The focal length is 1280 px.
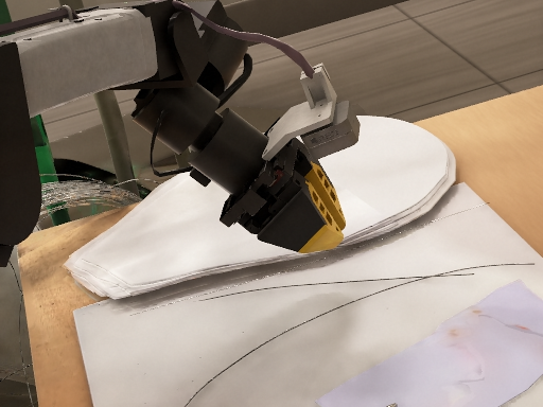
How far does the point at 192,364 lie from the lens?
3.460ft

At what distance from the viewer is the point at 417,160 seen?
1.286 meters

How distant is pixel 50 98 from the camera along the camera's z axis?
2.836 feet

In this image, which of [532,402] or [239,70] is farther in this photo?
[239,70]

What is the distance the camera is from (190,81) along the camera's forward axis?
1.003 meters

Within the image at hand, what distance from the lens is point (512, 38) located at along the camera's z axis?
240.2 centimetres

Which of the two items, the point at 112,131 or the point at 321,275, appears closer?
the point at 321,275

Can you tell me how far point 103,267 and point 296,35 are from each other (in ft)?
5.068

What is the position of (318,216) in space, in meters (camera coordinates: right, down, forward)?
(0.039, 0.011, 1.049)

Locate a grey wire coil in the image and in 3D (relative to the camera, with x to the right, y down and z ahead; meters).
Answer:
(87, 187), at (-0.192, -0.017, 1.341)

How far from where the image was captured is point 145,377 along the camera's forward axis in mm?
1052

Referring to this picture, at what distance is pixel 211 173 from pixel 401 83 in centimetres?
131.4

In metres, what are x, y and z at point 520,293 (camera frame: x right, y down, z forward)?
(0.201, 0.072, 1.037)

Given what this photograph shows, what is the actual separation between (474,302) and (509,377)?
11.6 cm

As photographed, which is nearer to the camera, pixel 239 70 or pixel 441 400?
pixel 441 400

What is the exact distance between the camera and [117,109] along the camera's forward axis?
1492 millimetres

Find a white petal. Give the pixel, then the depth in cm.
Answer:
(134, 289), 116.9 cm

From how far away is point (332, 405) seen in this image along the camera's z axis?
0.956m

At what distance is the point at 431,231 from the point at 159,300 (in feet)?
0.835
